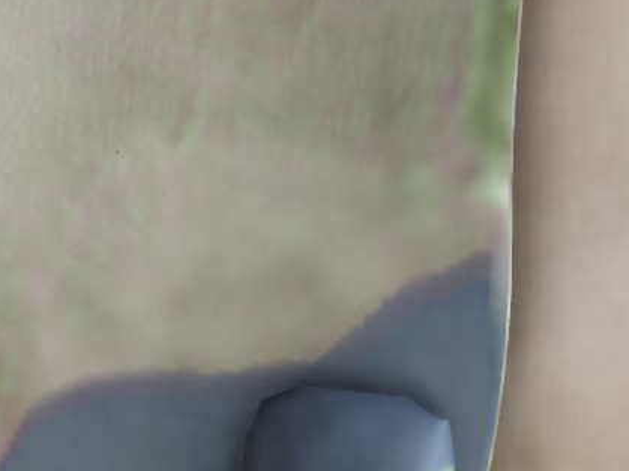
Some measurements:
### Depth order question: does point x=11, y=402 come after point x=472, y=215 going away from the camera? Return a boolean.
True

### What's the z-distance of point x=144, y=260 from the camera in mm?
Point x=144, y=260 sits about 103 mm away.

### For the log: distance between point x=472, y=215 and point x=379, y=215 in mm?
About 10 mm.

